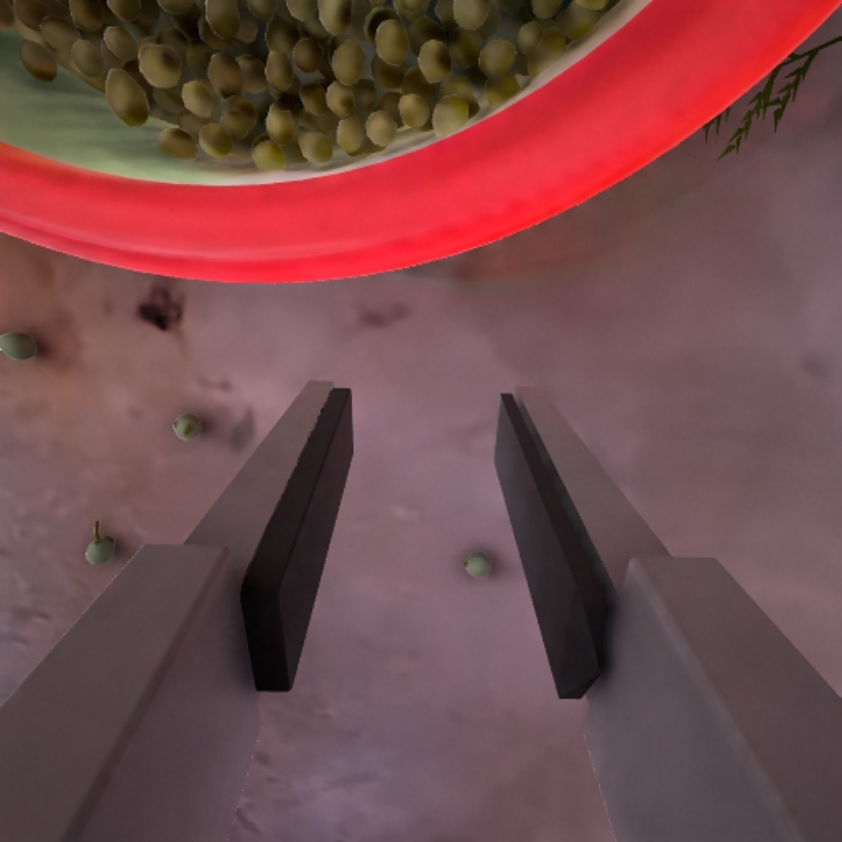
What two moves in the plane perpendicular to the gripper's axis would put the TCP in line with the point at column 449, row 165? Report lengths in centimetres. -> right: 0.7 centimetres; up: 4.1 centimetres
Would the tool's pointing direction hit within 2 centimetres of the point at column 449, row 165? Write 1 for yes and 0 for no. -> 0
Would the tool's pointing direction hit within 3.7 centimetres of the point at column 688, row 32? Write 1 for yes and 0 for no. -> 0
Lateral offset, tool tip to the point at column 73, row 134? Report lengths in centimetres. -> left: 10.9 centimetres
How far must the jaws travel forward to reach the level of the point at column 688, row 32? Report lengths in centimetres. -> 6.0 centimetres
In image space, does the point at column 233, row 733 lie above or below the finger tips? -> below
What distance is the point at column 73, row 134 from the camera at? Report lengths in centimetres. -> 15.1 centimetres
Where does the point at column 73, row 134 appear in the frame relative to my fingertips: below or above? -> above
